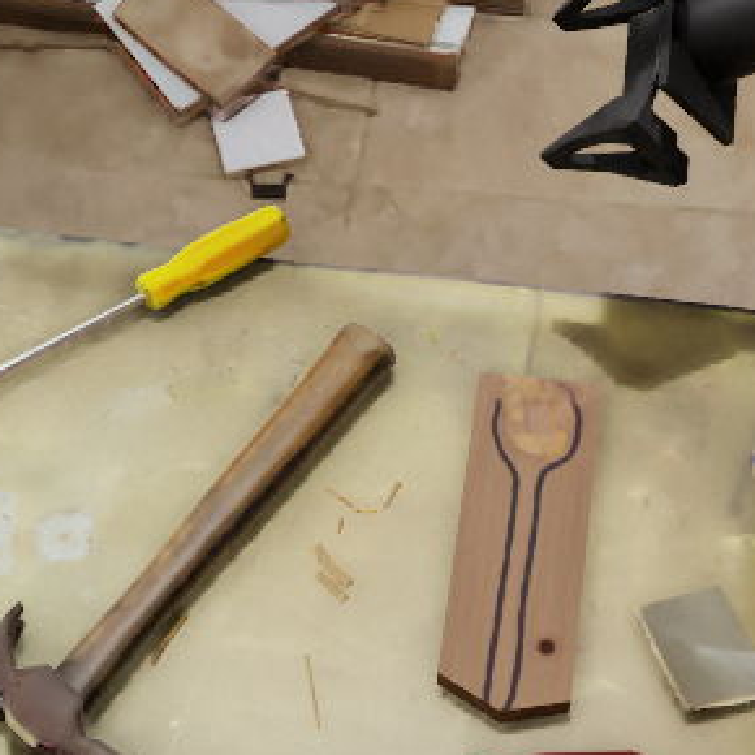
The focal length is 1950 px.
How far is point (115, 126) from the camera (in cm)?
224.7
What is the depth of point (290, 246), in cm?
213.5
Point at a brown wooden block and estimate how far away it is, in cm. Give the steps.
Pixel: (488, 657)
Endpoints: (455, 543), (585, 556)
Size in pixels = √((585 − 455)² + (556 − 543)²) = 131 px
True size ≈ 7.2 cm
Depth = focal length × true size ÷ size in pixels = 1950 × 7.2 ÷ 131 = 107.2 cm
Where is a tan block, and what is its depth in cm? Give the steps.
Pixel: (219, 71)
Endpoints: (166, 67), (218, 5)
Size in pixels = √((218 − 166)² + (67 − 5)²) = 81 px
True size ≈ 9.5 cm
Depth = focal length × true size ÷ size in pixels = 1950 × 9.5 ÷ 81 = 228.7 cm
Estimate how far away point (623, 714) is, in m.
1.048
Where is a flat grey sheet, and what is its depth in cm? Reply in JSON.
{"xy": [709, 652], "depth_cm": 105.6}
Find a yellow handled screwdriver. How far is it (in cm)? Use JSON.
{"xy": [251, 243], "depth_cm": 121.1}
